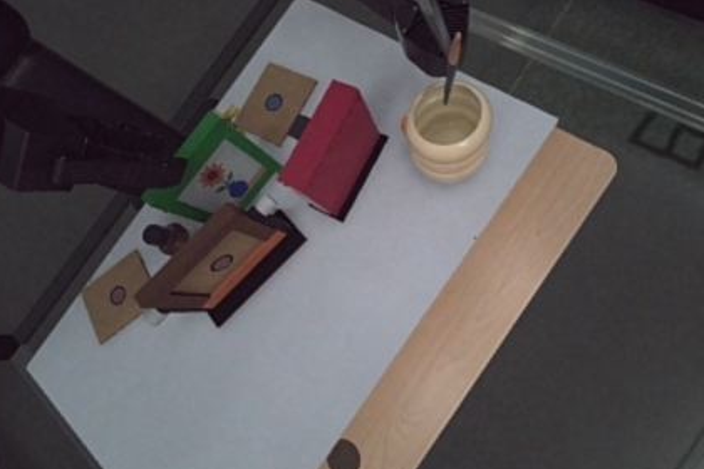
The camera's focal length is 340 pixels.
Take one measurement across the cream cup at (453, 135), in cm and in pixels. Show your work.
Real size ≈ 12.2 cm
Endpoints: (429, 86), (472, 173)
Apparent size = √((472 − 429)² + (173 − 86)²) = 97 px
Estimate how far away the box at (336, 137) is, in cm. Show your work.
Real size ≈ 14.4 cm
Endpoints: (304, 198), (360, 94)
Apparent size = √((360 − 304)² + (198 − 94)²) = 118 px
Depth = focal length × real size ÷ apparent size = 340 × 14.4 ÷ 118 = 41.5 cm
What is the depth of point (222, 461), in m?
0.477
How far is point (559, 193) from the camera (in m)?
0.467
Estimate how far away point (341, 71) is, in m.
0.557
